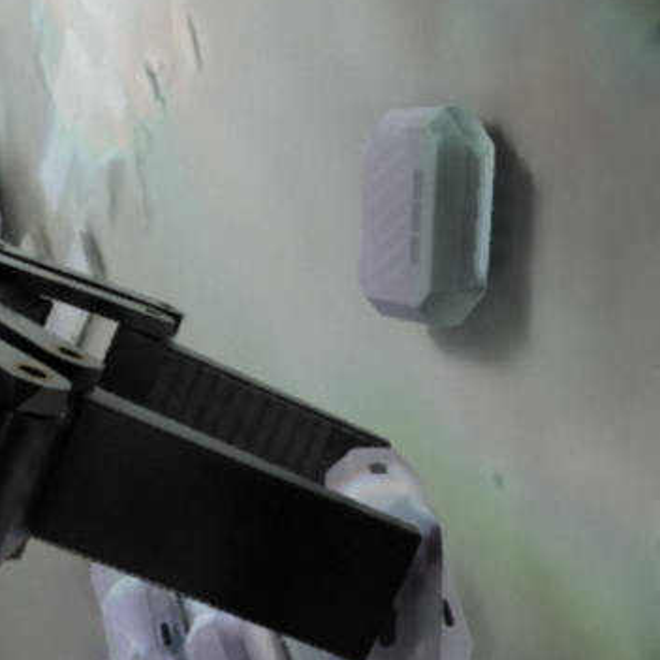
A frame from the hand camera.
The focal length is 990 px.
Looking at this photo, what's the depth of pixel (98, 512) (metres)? 0.153 m
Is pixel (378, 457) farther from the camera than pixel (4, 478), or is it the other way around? Pixel (378, 457)
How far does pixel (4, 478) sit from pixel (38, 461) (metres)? 0.005 m
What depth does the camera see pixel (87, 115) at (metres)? 0.504 m
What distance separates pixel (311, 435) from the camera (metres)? 0.223 m
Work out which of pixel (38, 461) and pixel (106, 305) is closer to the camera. Pixel (38, 461)
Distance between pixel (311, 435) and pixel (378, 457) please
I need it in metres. 0.025 m
